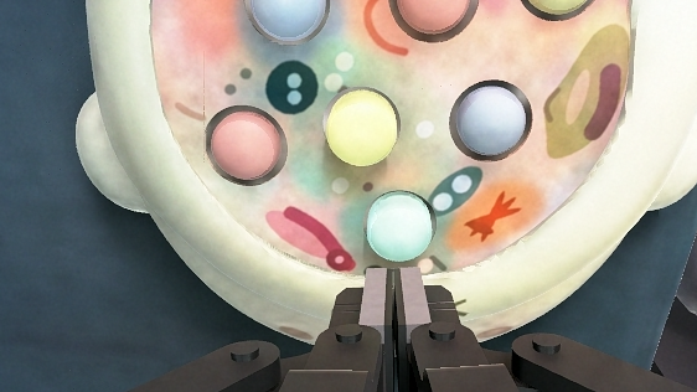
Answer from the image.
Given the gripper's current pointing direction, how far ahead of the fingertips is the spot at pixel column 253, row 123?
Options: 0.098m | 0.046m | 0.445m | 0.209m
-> 0.046m
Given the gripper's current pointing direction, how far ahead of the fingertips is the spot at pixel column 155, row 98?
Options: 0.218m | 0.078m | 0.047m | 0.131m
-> 0.047m
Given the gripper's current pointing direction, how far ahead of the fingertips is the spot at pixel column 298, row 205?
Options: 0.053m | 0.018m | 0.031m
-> 0.053m
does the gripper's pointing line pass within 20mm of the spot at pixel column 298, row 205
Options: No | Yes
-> No
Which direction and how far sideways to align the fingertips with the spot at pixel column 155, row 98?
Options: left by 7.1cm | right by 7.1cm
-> left by 7.1cm
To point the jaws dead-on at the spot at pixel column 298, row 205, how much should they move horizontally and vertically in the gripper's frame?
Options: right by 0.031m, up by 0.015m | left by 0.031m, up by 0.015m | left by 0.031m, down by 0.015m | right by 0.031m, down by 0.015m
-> left by 0.031m, up by 0.015m
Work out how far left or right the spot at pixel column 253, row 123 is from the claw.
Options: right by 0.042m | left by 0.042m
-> left by 0.042m
